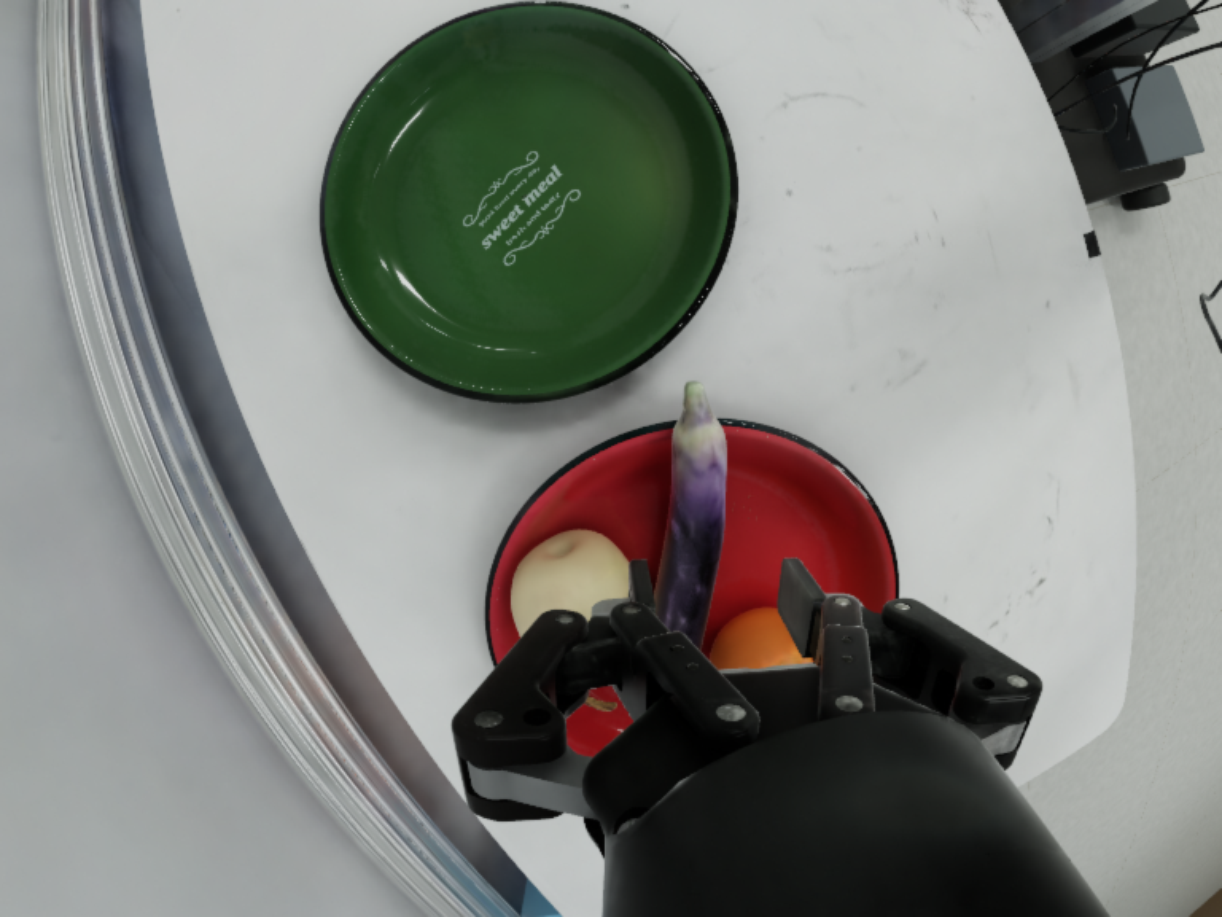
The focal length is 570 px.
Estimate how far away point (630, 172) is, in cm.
28.6
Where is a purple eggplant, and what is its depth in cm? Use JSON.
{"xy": [700, 543], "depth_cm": 27.6}
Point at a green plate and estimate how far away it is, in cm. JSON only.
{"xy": [549, 247], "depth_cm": 29.5}
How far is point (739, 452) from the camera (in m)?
0.307
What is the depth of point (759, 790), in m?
0.064
